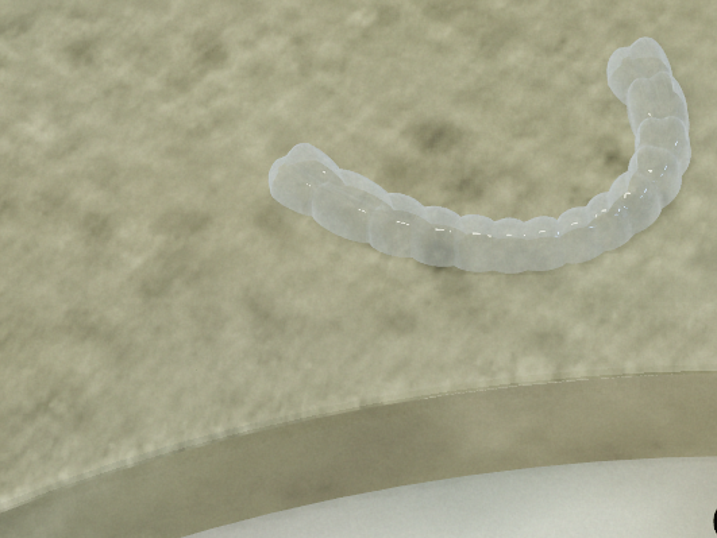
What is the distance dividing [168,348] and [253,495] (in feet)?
0.086

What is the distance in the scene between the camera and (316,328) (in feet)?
1.545

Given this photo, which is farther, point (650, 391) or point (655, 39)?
point (655, 39)

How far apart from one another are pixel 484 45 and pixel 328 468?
0.080m

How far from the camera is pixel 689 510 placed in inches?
18.93

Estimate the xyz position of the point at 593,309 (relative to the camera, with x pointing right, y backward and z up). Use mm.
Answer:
(36, -465, -6)

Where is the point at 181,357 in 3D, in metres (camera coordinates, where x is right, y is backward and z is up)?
(-0.027, -0.471, -0.014)

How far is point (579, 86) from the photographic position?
1.623 ft

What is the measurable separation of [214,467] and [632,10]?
10.6 cm

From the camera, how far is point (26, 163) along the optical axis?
502 millimetres

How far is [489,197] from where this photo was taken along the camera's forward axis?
48.2 centimetres

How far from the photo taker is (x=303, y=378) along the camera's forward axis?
0.465 metres

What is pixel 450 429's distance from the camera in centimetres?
46.5

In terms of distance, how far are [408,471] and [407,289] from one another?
0.092ft

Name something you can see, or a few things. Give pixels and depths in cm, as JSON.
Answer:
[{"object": "clear mouth guard", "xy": [301, 177], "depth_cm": 48.1}]

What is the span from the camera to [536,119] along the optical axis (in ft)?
1.613

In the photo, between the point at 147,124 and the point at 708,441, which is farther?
the point at 147,124
